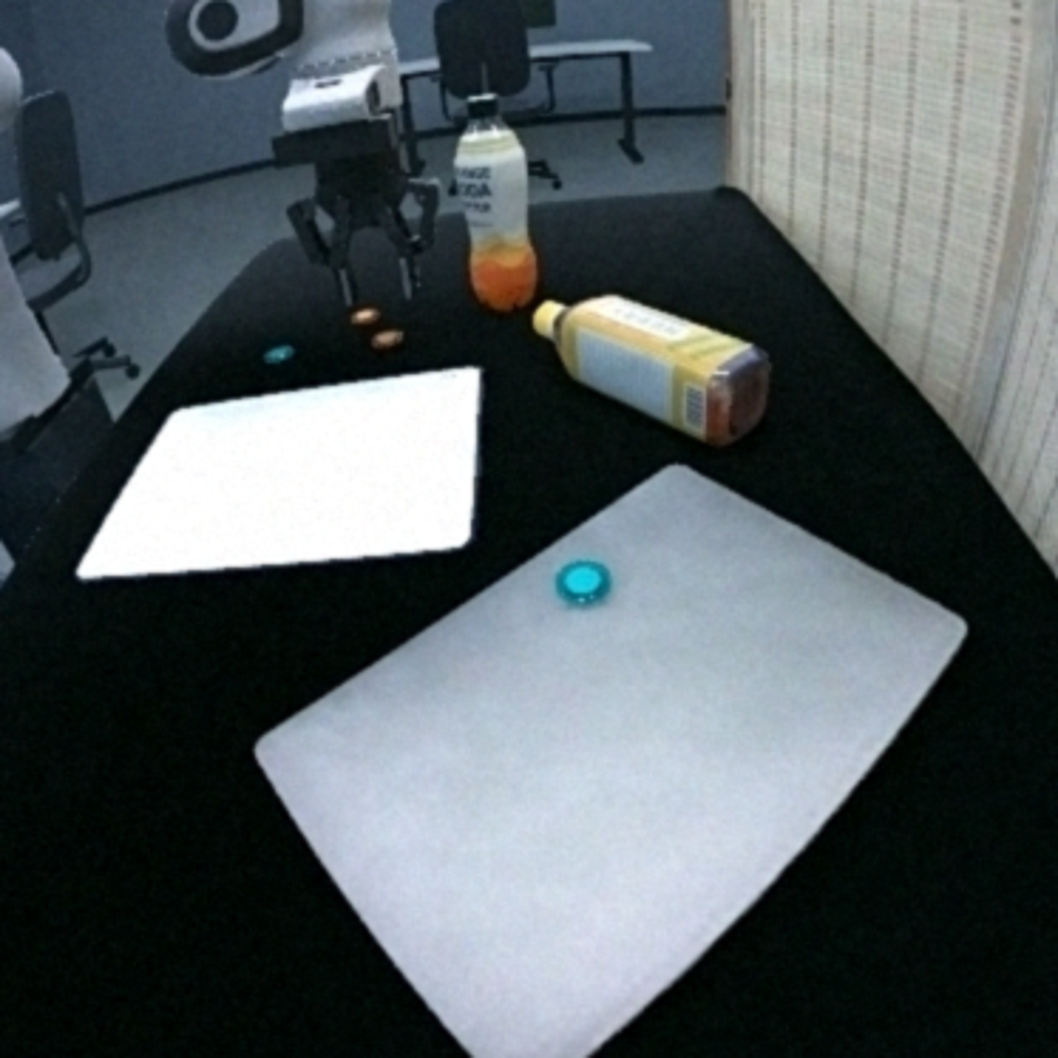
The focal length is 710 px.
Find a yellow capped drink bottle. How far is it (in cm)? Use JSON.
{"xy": [619, 338], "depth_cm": 50.1}
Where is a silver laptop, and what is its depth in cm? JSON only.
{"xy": [772, 679], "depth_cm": 31.4}
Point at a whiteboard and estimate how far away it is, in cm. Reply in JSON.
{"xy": [333, 446], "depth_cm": 51.6}
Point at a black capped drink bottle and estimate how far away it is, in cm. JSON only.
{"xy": [489, 216], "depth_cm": 62.4}
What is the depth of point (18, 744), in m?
0.306
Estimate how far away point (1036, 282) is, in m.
0.572
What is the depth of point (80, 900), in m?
0.238
